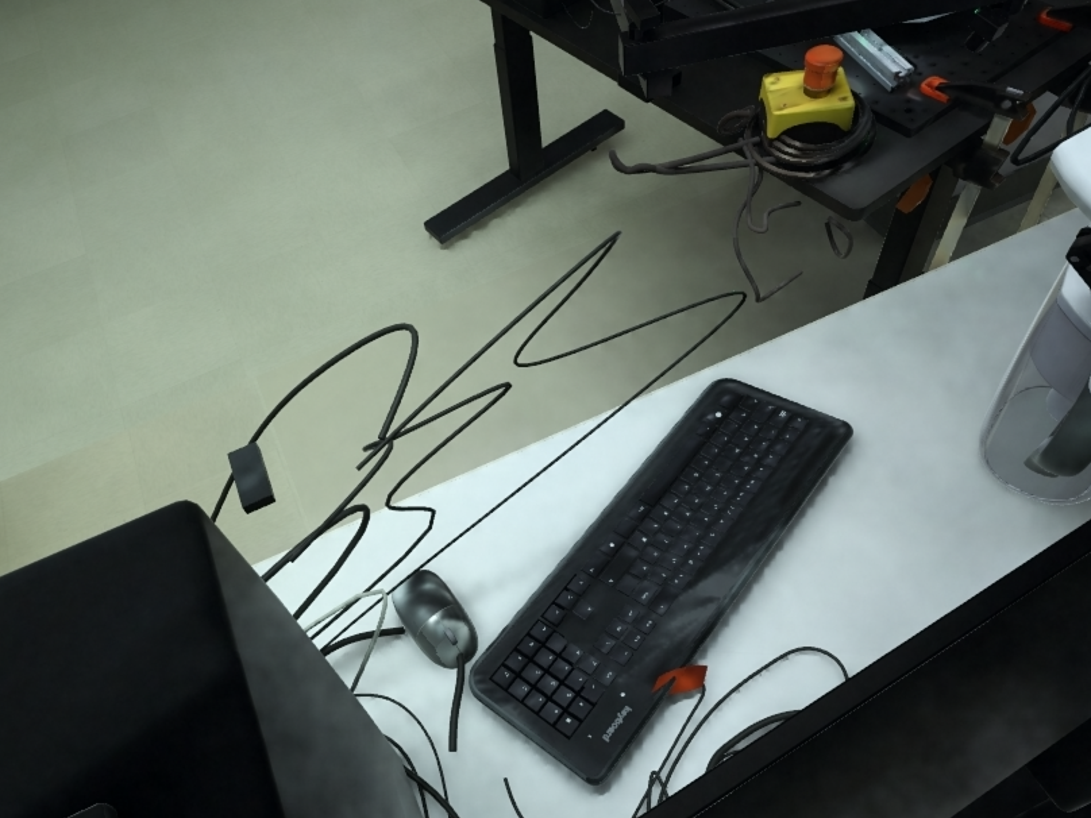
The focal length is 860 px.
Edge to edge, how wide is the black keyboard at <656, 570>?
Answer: approximately 159 mm
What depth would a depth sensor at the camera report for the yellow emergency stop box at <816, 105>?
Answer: approximately 979 mm
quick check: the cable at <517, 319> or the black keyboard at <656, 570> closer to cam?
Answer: the cable
